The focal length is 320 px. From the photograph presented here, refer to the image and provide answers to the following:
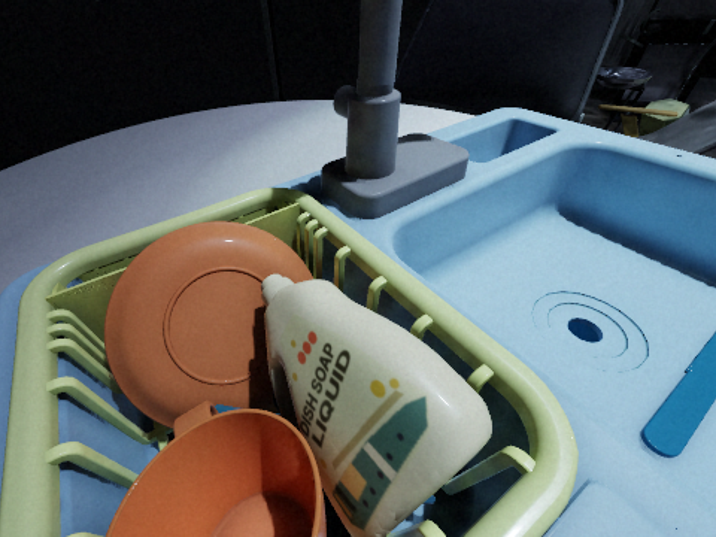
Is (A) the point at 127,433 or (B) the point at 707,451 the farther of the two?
(B) the point at 707,451

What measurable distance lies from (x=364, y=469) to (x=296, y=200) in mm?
134

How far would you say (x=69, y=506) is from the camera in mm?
79

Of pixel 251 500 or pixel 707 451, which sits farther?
pixel 707 451

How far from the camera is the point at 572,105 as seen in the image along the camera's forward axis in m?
0.813

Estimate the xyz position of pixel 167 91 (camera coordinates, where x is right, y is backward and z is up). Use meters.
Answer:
(-0.530, -0.830, 0.486)

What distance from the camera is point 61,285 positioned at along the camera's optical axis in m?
0.131

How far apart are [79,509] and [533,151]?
0.292m

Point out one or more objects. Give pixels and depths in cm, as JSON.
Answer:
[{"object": "white container", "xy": [378, 446], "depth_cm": 8.9}, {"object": "toy knife", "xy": [667, 431], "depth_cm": 16.1}, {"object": "yellow dish rack", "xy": [85, 319], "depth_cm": 13.3}]

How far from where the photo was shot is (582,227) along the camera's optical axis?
0.904ft

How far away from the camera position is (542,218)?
28.0 cm

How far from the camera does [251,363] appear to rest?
0.468 ft

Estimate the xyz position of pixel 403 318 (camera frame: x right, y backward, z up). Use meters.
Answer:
(0.017, -0.140, -0.021)

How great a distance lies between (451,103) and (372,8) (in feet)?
3.149

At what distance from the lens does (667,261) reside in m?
0.247

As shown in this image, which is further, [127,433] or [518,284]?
[518,284]

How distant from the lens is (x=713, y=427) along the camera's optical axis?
167 mm

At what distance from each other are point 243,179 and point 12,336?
12.88 inches
